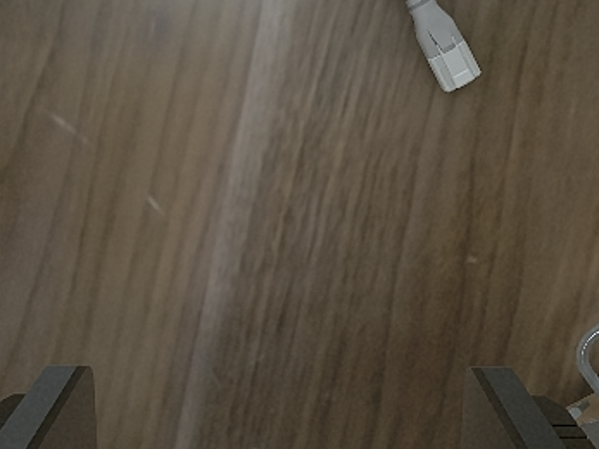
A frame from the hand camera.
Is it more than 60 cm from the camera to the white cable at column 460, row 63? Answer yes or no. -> no
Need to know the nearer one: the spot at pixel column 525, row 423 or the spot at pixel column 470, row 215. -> spot at pixel column 525, row 423
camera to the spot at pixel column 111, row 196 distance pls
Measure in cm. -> 27.9
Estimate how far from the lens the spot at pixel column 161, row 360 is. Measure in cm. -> 29.0
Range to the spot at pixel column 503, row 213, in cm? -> 28.1
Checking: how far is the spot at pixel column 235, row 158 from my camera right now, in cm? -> 27.7
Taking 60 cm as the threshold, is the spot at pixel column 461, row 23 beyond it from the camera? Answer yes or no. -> no
